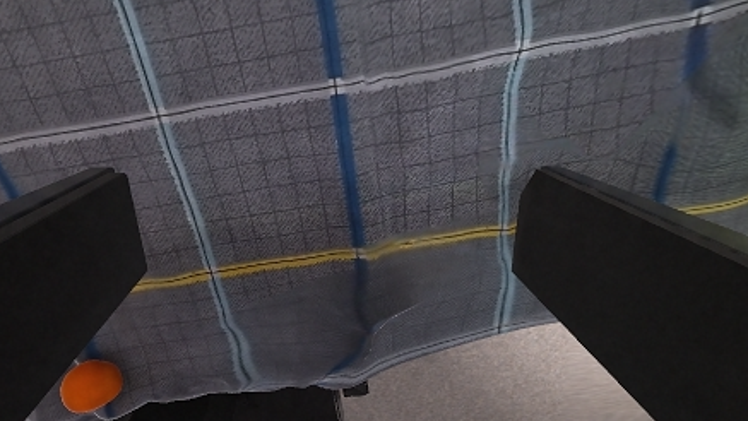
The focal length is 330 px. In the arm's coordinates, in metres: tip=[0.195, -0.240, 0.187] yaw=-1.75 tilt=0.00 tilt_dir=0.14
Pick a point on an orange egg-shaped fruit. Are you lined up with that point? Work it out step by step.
Orange egg-shaped fruit: pixel (103, 380)
Spot straight below the gripper: (321, 122)
Error right in the image ≈ -0.154 m
Error up in the image ≈ -0.179 m
Image right, in the arm's axes = (cos(yaw), sin(yaw)) = (cos(-1.75), sin(-1.75)) = (-0.178, -0.984)
Image up, in the arm's axes = (-sin(yaw), cos(yaw)) = (0.984, -0.178)
Move = error right × image right + error up × image up = -0.154 × (-0.178, -0.984) + (-0.179) × (0.984, -0.178) = (-0.149, 0.183) m
Target = tip + move = (0.195, -0.240) + (-0.149, 0.183) = (0.046, -0.057) m
Distance to move = √((-0.149)² + 0.183²) = 0.236 m
Lined up (within 0.02 m)? 0.236 ≥ 0.02, so no
